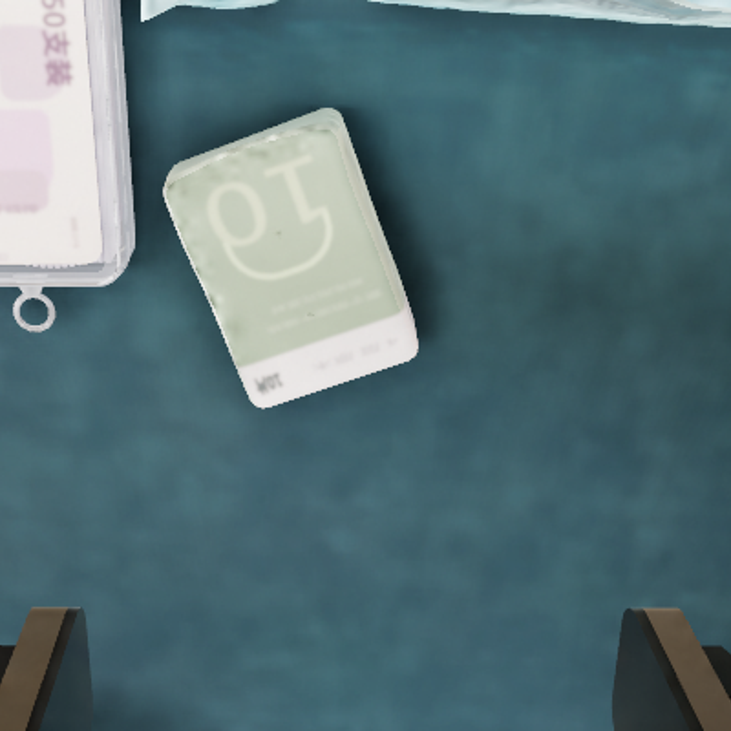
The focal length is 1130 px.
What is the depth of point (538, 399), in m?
0.35
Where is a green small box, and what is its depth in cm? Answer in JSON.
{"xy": [313, 289], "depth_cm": 31.1}
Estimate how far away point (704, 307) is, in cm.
33.8
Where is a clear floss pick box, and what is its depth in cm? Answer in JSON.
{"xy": [59, 128], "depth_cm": 29.5}
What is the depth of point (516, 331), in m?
0.34
